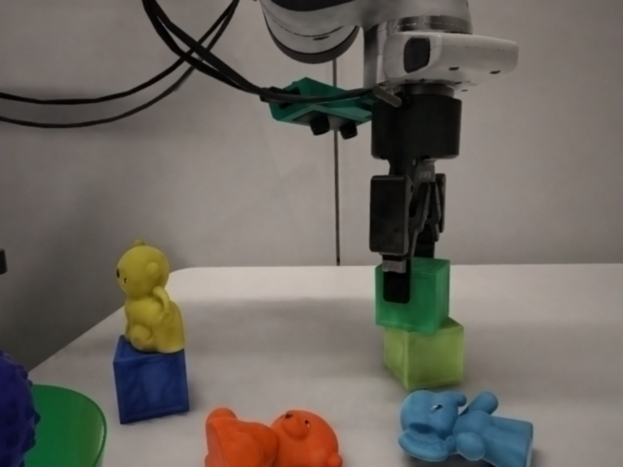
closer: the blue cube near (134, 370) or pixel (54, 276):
The blue cube near (134, 370)
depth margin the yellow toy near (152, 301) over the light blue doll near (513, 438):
3in
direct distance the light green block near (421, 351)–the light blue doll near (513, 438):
4in
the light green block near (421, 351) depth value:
15in
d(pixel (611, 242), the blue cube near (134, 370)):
33in
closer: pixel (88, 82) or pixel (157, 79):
Pixel (157, 79)
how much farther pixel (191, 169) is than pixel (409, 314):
18in
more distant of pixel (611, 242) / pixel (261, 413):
Pixel (611, 242)
